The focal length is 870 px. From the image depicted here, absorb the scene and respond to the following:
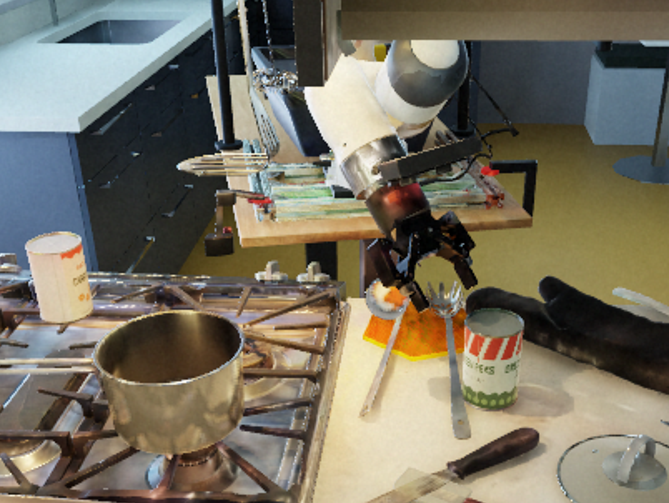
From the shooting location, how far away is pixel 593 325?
1.231 meters

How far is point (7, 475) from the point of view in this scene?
1071 millimetres

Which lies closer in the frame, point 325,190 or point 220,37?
point 325,190

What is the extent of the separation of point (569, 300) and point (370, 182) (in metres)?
0.398

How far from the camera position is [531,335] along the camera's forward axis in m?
1.243

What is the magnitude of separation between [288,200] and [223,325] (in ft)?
2.433

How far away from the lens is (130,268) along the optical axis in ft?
9.105

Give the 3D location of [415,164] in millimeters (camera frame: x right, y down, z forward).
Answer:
(97, -103, 1047)

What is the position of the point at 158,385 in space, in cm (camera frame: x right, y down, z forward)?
(-18.5, 14.2, 92.0)

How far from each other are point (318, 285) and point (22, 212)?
1.471 meters

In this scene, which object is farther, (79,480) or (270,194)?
(270,194)

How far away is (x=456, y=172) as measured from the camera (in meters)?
1.956

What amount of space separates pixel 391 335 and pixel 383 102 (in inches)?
13.36

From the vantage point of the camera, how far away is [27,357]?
133.1cm

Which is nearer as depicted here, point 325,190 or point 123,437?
point 123,437

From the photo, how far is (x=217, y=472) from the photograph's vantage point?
1.048 meters

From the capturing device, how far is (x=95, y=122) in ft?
8.464
